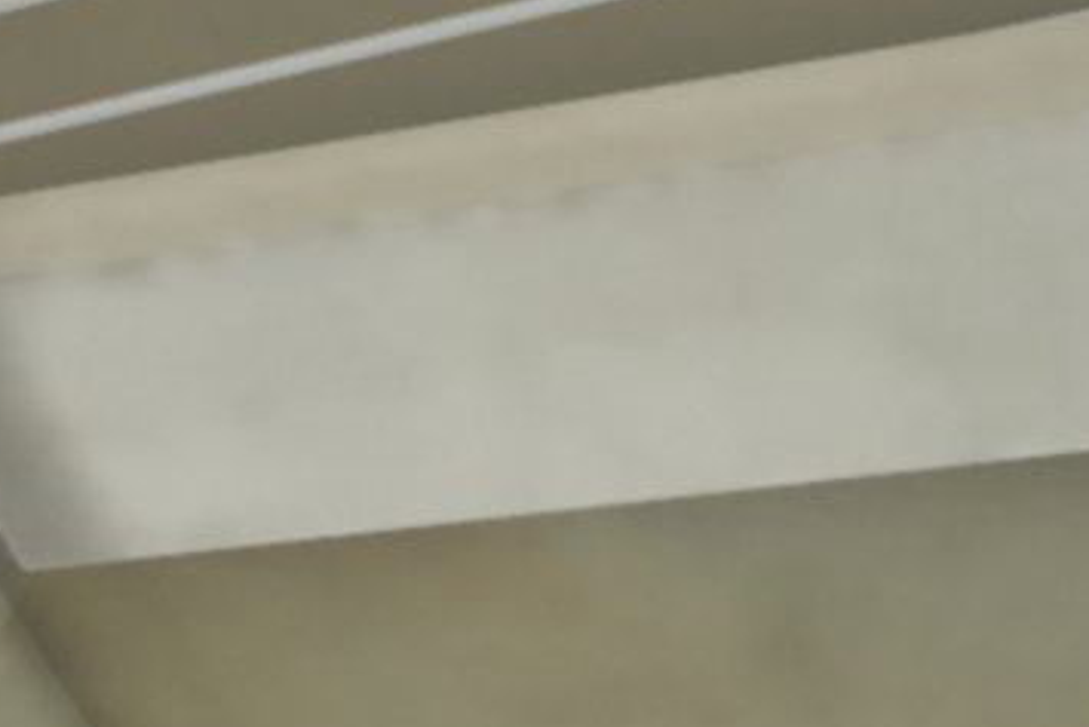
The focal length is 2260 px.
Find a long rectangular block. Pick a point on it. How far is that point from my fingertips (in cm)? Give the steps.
Where the fingertips would meet: at (531, 720), depth ≈ 10.5 cm
Long rectangular block: at (722, 314), depth ≈ 15.4 cm
Ahead = object depth - fingertip depth = 15.4 - 10.5 = 4.9 cm
Right of the fingertips ≈ 1.1 cm
Down from the fingertips ≈ -2.6 cm
Total distance = √(ahead² + right² + down²) = √(4.9² + 1.1² + (-2.6)²) = 5.7 cm
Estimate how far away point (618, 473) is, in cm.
16.5
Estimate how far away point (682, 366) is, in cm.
15.7
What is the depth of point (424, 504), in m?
0.17
